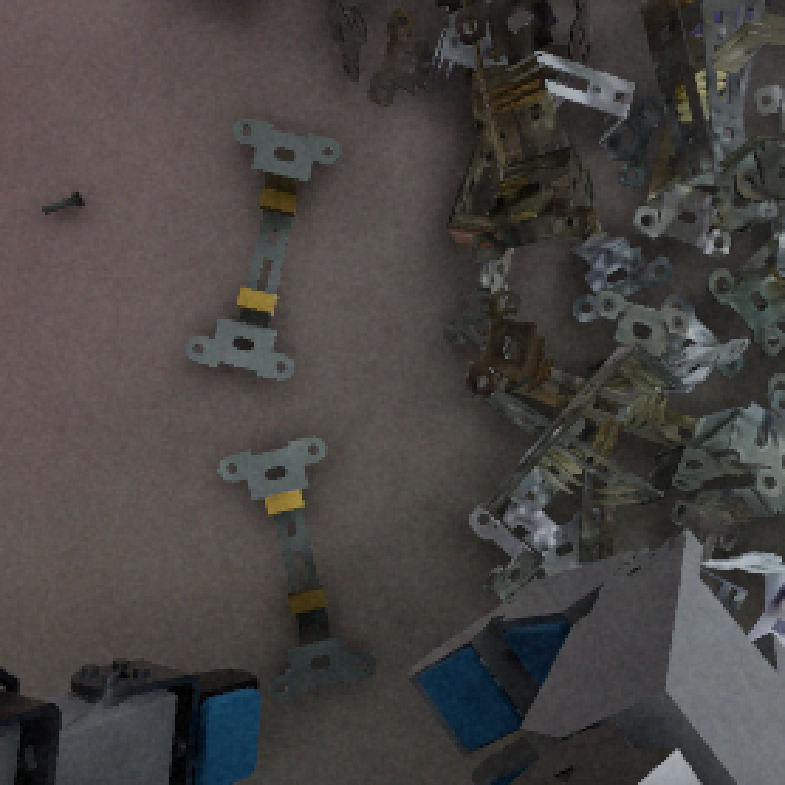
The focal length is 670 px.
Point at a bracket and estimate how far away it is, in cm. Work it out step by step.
Position in the image: (343, 664)
Edge pixels: (271, 452), (324, 684)
Size in the image = √((324 - 271)² + (684 - 452)²) = 238 px
True size ≈ 7.5 cm
Depth = focal length × true size / size in the image = 670 × 7.5 / 238 = 21.1 cm
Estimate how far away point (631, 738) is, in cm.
7.3
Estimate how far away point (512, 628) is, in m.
0.156
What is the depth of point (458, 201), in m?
0.225
